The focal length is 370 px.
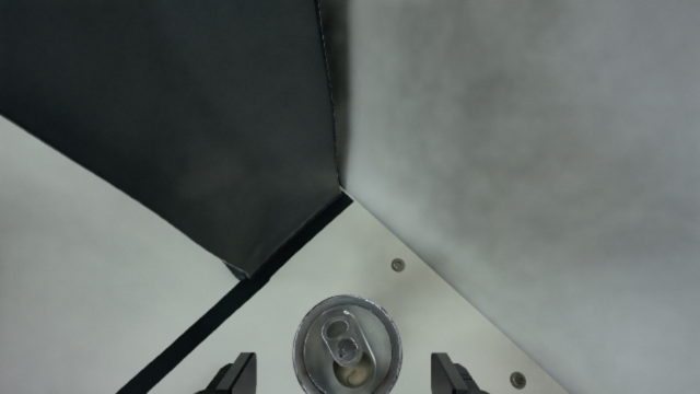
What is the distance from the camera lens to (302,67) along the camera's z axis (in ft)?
0.63

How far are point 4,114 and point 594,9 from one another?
0.18 m

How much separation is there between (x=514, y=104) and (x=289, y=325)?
0.27 metres

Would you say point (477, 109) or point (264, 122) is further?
point (264, 122)

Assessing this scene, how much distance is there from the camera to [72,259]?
0.36 metres

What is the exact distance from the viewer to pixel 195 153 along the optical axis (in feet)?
0.66

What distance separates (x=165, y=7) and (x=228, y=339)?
0.907 ft

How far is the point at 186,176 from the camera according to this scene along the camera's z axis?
0.20 m

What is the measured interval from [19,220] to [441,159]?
1.388 feet

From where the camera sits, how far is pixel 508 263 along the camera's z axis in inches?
9.38

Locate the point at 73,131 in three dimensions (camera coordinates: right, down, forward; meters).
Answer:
(-0.100, -0.024, 0.134)

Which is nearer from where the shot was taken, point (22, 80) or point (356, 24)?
point (22, 80)

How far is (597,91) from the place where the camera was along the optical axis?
0.392ft

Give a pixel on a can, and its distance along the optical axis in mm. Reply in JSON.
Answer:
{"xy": [348, 351], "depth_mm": 182}

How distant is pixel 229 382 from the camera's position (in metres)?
0.15

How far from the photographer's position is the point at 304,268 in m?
0.35

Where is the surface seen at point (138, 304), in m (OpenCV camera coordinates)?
(-0.195, 0.100, 0.341)
